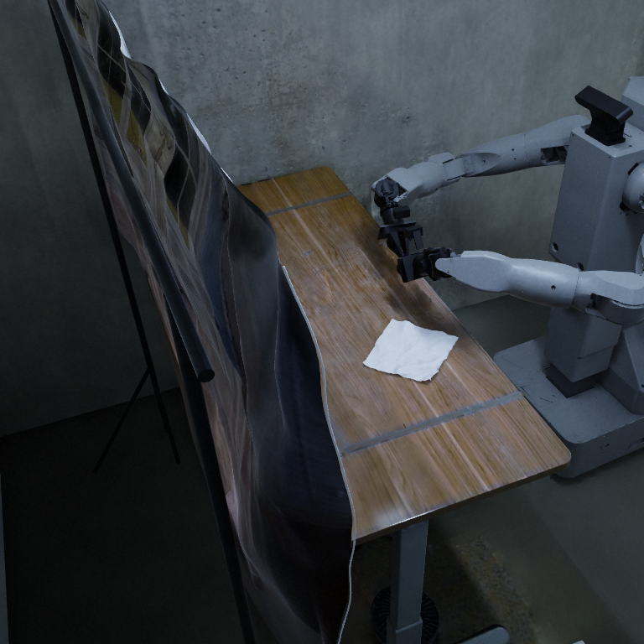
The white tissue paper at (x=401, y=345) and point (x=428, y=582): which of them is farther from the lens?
point (x=428, y=582)
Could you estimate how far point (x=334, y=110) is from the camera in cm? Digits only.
255
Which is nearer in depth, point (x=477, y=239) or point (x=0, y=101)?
point (x=0, y=101)
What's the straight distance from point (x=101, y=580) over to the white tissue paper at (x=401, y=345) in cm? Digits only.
131
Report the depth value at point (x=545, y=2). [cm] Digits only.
258
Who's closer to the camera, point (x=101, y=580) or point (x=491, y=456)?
point (x=491, y=456)
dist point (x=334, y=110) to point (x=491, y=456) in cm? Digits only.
143
